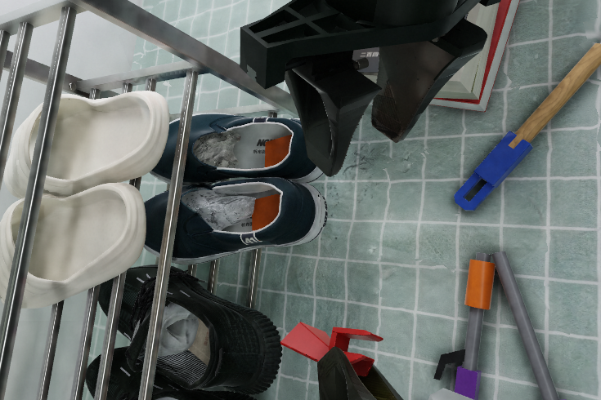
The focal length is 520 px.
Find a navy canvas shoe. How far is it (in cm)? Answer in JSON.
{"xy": [209, 223], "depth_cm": 59.2}
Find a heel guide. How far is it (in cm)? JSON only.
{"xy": [313, 341], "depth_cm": 39.9}
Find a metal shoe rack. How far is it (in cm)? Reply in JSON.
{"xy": [61, 7], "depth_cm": 40.4}
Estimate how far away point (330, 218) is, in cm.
62.3
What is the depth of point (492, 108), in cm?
53.7
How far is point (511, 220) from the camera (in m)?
0.50
